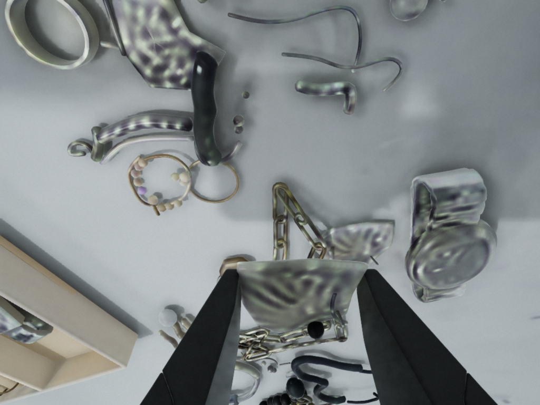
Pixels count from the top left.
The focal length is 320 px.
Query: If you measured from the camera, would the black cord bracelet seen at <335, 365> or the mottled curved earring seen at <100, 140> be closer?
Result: The mottled curved earring
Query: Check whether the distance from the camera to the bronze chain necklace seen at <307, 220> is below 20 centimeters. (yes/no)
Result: Yes
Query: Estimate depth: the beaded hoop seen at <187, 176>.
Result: ~12.6 centimeters
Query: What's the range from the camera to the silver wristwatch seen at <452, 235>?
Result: ~13.2 centimeters
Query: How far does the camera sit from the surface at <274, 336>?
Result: ~20.7 centimeters
